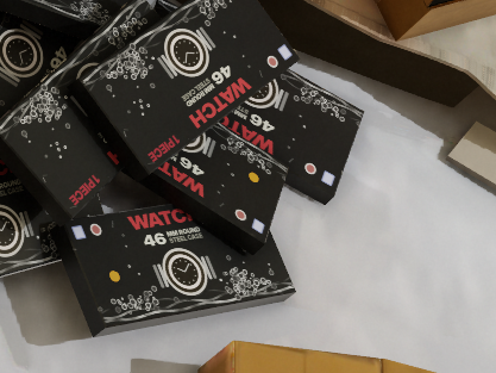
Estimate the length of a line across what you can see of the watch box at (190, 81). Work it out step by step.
Actual size ≈ 8.3 cm
Edge pixels: (150, 27), (219, 121)
Size in pixels = √((219 − 150)² + (121 − 27)²) = 117 px
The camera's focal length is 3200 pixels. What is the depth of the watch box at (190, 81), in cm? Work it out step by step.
Distance from the camera = focal length × actual size / size in pixels = 3200 × 8.3 / 117 = 227.0 cm
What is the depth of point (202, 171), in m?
2.302
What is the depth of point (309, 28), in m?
2.424
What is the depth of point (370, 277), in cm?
238.6
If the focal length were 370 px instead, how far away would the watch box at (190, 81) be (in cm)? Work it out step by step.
Distance from the camera = focal length × actual size / size in pixels = 370 × 8.3 / 117 = 26.2 cm
